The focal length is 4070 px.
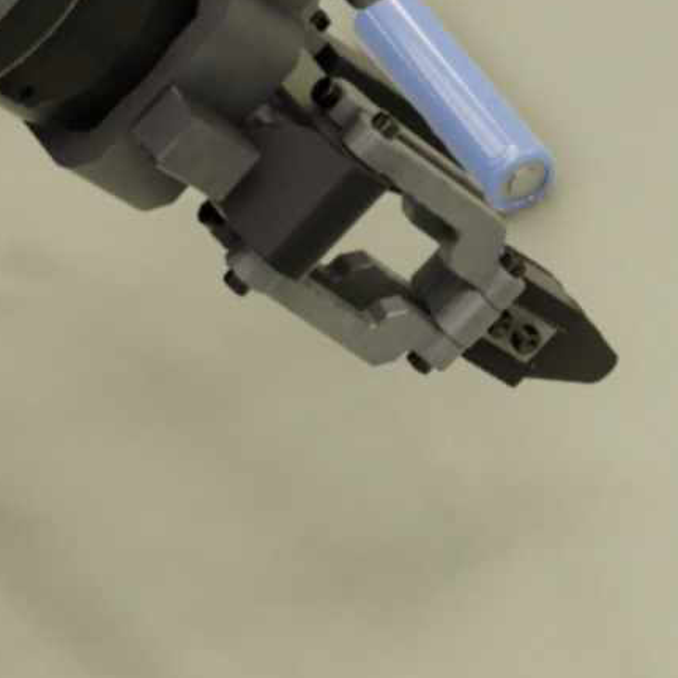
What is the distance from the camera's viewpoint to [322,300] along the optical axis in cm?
73.9

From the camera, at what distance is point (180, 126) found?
70.1cm

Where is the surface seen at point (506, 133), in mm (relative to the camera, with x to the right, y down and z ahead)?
(38, -46, 918)

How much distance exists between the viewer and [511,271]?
753 millimetres

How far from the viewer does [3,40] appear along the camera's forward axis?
670mm

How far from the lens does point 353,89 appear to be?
738 mm

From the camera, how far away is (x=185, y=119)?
0.701m

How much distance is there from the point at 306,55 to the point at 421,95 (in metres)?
0.167

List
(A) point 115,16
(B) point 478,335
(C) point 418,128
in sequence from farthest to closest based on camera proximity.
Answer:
(C) point 418,128 → (B) point 478,335 → (A) point 115,16

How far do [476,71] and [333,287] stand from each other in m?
0.189

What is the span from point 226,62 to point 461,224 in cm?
6.0

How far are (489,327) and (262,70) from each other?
8.4cm

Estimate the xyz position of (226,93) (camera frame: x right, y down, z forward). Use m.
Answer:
(-0.020, -0.043, 0.714)

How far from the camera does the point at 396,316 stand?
0.748m

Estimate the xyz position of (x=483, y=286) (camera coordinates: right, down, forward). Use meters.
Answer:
(0.027, -0.010, 0.752)

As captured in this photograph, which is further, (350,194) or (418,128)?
(418,128)

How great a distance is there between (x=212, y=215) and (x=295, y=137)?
0.086 ft

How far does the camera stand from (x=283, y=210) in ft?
2.368

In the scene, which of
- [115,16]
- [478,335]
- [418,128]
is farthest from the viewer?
[418,128]

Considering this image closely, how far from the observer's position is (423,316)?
2.473 feet

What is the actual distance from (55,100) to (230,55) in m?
0.032
